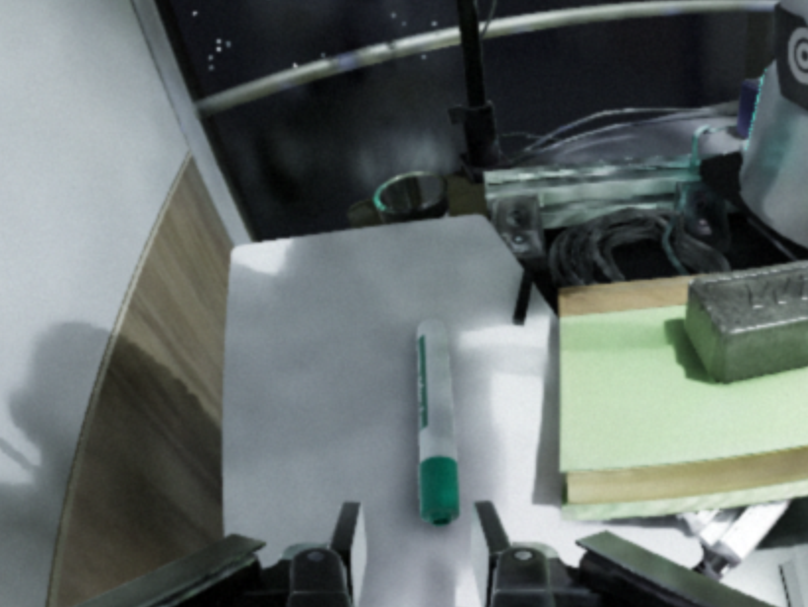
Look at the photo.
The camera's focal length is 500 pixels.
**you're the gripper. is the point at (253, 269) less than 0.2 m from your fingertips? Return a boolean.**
false

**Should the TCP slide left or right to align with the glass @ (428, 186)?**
Right!

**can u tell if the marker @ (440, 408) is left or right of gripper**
Right for the marker @ (440, 408).

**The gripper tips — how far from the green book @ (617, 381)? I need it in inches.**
4.6 in.

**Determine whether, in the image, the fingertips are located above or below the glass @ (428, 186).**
In the image, the fingertips are below the glass @ (428, 186).

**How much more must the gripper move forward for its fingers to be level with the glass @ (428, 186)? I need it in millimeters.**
The glass @ (428, 186): 287 mm.

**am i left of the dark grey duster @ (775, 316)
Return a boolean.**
true

